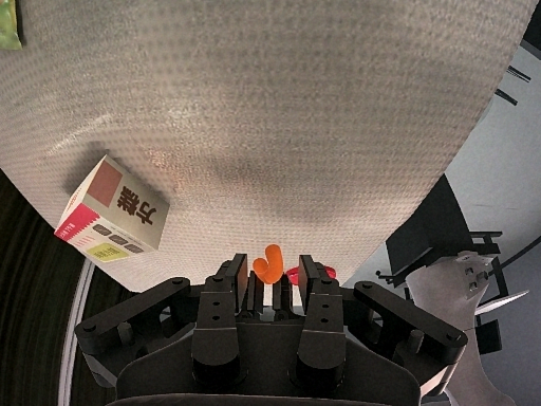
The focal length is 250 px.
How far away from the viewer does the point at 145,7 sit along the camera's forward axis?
0.110m

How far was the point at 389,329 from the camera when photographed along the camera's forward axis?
0.262 feet

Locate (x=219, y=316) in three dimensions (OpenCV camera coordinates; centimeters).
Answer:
(-1.6, 3.6, 7.2)

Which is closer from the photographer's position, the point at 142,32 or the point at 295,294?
the point at 142,32

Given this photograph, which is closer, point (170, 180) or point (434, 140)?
point (434, 140)

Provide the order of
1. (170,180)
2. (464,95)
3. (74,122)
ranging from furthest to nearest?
1. (170,180)
2. (74,122)
3. (464,95)

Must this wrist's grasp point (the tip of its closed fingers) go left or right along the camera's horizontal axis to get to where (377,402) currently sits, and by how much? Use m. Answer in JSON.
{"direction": "right", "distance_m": 0.024}

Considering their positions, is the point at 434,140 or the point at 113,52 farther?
the point at 434,140

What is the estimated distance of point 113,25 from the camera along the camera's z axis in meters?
0.116

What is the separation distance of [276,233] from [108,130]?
23.8 centimetres

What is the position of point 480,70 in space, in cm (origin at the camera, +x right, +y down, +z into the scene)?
(16.5, -10.4, 12.7)

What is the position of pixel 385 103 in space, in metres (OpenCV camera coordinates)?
(0.088, -0.077, 0.168)

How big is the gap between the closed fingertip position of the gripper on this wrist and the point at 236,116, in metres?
0.119

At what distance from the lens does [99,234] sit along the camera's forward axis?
225mm

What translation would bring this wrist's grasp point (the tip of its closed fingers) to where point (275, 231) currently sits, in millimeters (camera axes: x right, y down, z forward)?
(5, -5, 179)

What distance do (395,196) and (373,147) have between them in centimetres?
8.6

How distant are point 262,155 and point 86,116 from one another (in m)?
0.172

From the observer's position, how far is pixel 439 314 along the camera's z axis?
34.4 cm

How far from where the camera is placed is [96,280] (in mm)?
733

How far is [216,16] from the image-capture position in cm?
12.1

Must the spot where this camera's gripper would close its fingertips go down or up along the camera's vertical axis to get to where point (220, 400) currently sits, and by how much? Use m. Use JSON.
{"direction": "up", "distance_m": 0.019}

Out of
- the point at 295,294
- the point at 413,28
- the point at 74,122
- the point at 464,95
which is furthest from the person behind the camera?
the point at 295,294

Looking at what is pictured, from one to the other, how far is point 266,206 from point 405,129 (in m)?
0.168

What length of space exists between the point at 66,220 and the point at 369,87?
0.314 m

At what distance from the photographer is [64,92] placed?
15.1cm

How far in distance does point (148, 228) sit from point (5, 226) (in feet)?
1.673

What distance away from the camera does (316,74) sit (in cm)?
15.4
